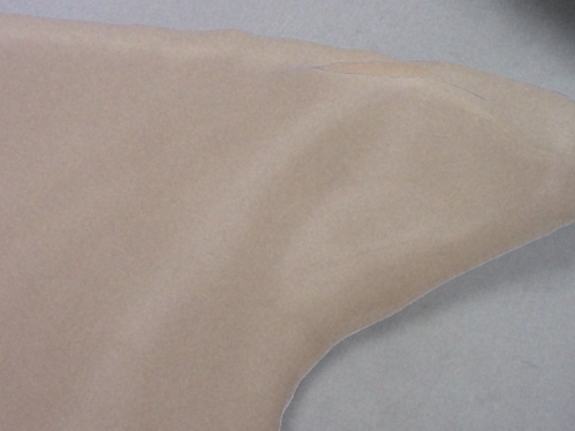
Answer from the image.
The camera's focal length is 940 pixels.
### Point (467, 357) — depth in mm?
345 mm

### Distance, point (338, 41) to point (467, 357) in mm?
174 mm

### Point (337, 395) from point (531, 404), distance in mm?
69 mm

### How far away does point (345, 373) sit from the point where this was shot in mm?
344 mm

